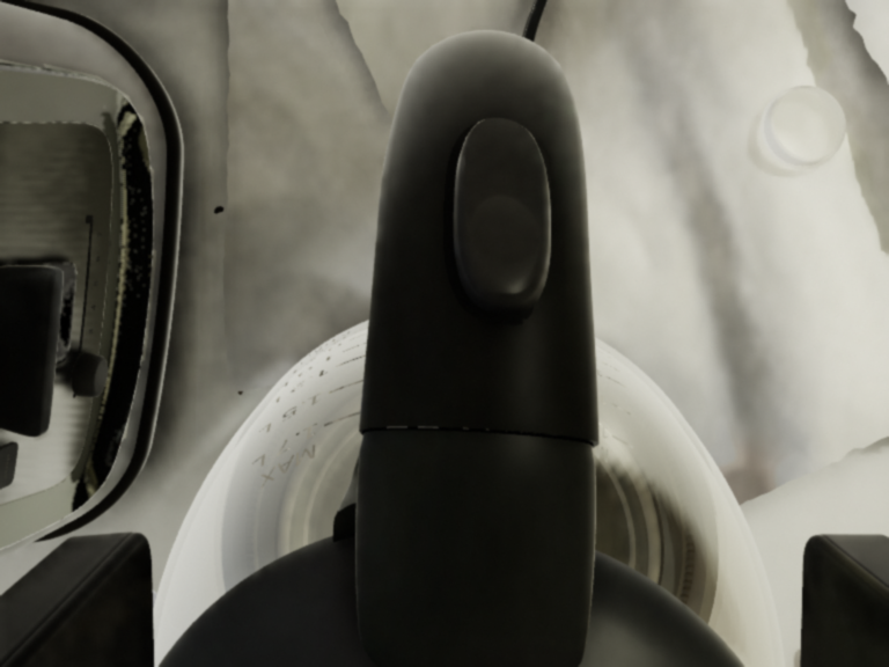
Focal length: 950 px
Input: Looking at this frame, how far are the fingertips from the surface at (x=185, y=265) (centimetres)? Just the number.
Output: 26.4
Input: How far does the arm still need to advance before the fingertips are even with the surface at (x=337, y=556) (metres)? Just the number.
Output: 0.044
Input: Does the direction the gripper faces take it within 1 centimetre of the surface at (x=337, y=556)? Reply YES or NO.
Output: NO
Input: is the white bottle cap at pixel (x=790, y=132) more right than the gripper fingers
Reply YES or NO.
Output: YES
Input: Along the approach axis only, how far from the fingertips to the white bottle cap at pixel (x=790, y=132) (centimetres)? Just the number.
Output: 21.0
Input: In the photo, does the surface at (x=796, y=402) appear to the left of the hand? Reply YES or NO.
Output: NO
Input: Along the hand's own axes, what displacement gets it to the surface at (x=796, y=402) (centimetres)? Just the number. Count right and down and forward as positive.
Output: [11.2, 1.6, 21.0]
